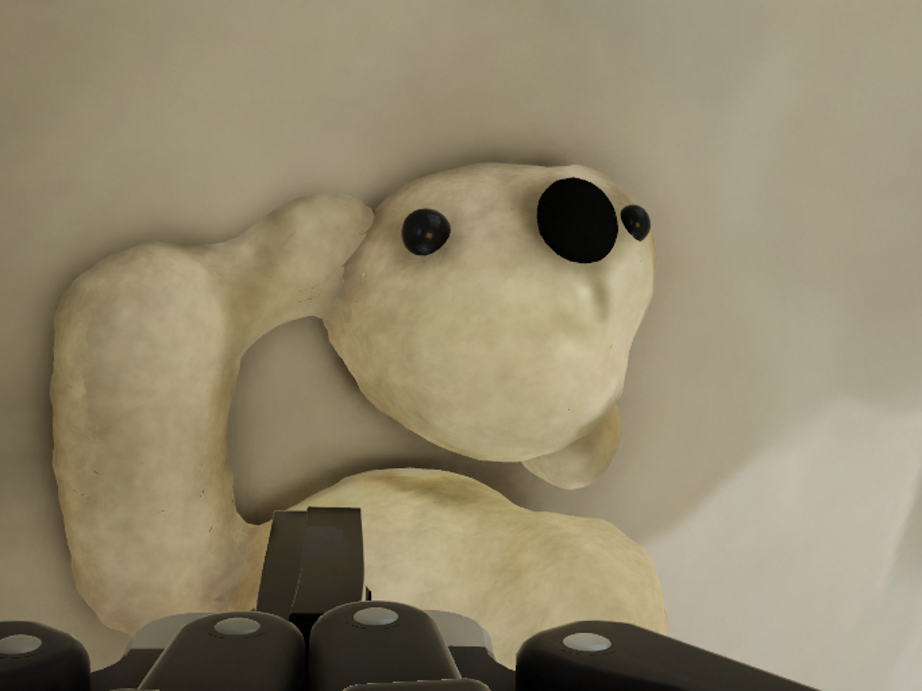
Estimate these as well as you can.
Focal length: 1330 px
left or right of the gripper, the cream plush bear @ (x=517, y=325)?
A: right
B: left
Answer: A
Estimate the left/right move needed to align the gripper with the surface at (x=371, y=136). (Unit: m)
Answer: Right 0.006 m.
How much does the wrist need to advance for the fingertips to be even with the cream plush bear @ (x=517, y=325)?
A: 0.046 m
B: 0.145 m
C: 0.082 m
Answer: A
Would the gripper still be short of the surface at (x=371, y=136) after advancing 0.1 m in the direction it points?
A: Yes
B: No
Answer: B
